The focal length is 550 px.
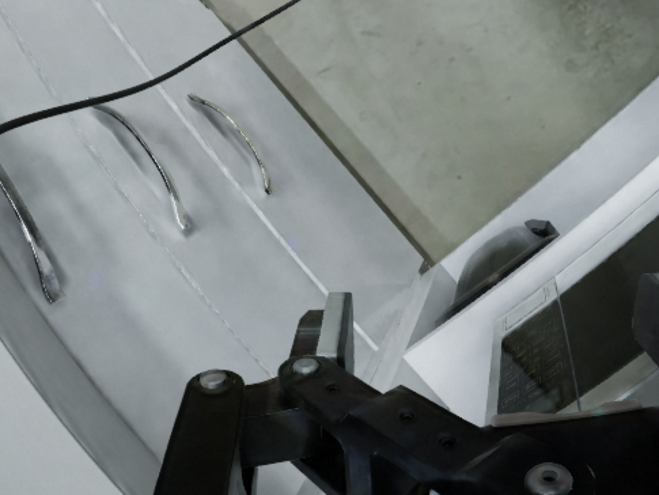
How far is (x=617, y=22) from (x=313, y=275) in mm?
761

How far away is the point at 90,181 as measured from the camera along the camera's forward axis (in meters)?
0.490

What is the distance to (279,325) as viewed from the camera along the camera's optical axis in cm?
58.2

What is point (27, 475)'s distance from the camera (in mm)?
331

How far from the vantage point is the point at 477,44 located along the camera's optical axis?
99.6 cm

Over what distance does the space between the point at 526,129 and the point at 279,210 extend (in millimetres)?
561

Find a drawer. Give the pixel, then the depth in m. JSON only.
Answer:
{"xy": [295, 204], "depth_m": 0.779}

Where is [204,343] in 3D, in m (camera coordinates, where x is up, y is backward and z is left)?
(-0.087, -0.483, 0.111)

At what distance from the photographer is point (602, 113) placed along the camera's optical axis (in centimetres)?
95.8

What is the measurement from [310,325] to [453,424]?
0.061m

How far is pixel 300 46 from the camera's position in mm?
1107

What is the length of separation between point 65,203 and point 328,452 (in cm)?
41.3

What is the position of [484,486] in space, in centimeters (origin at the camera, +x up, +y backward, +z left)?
(-3.3, -6.8, -2.0)

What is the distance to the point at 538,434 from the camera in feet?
0.289

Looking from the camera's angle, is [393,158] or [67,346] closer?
[67,346]

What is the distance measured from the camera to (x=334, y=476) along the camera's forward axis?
108mm

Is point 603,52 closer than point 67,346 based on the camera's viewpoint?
No
